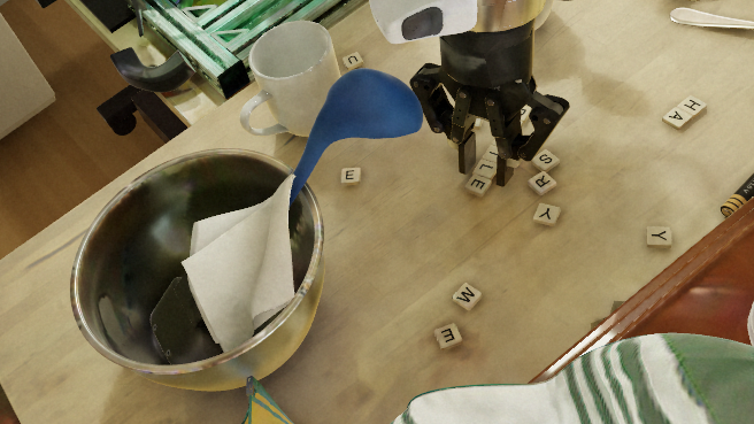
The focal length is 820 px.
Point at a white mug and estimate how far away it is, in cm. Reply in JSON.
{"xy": [294, 90], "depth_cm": 79.5}
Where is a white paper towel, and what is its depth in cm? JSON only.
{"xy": [222, 269], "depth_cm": 67.6}
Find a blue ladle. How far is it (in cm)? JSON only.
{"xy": [366, 91], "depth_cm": 64.4}
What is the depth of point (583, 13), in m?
0.87
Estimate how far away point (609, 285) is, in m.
0.68
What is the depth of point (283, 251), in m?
0.64
